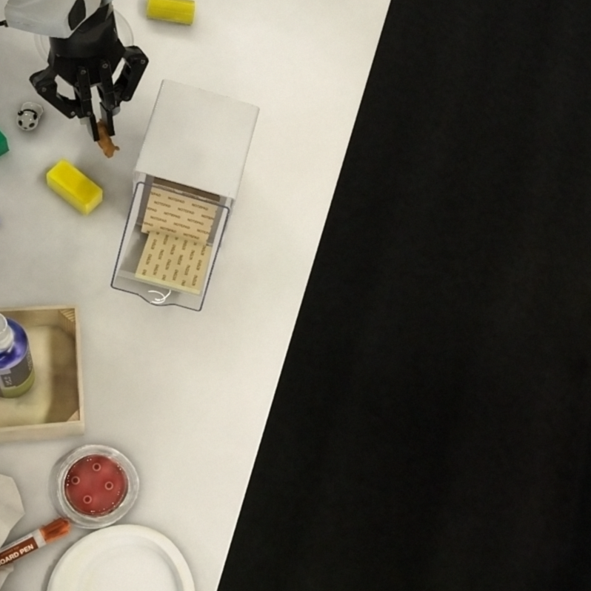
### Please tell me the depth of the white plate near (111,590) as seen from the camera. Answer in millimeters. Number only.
882

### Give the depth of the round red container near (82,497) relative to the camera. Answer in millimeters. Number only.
907

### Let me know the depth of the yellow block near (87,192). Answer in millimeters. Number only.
997

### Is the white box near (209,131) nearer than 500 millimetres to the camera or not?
No

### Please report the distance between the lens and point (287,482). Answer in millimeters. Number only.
1748

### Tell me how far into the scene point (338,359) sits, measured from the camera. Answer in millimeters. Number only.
1866

